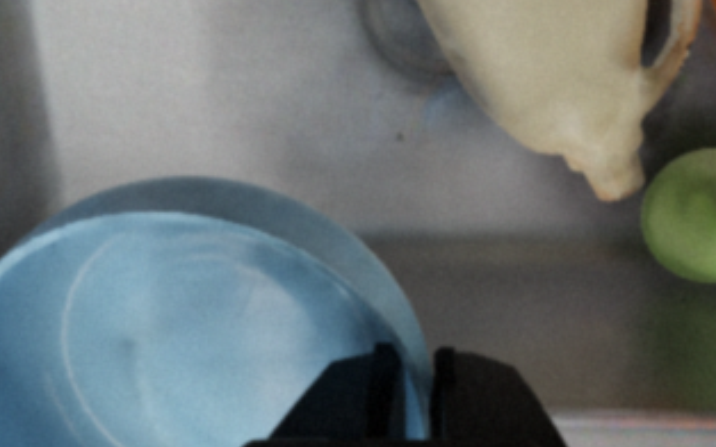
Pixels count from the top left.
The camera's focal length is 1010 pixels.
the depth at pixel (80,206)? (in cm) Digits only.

14.9

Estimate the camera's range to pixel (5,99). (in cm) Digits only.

26.5

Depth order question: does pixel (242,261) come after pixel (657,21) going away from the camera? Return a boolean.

False

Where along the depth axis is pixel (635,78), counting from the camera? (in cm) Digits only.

22.8

